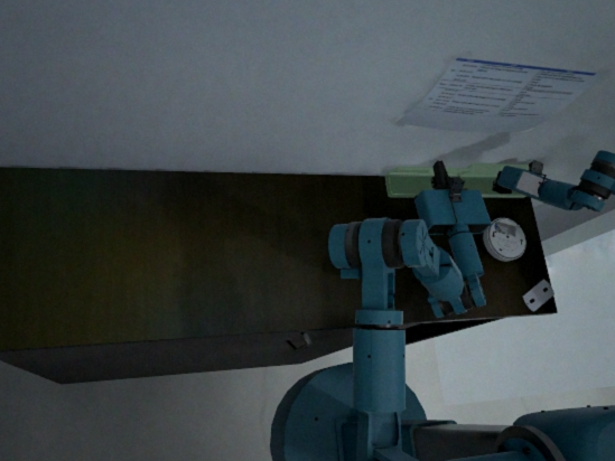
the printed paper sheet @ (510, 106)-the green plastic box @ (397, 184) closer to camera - The printed paper sheet
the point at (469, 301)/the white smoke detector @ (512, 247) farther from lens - The white smoke detector @ (512, 247)
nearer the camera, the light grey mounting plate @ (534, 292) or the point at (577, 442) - The point at (577, 442)
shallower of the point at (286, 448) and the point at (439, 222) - The point at (439, 222)
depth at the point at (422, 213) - 1.145 m
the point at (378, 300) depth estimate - 0.851 m
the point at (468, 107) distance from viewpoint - 0.995 m
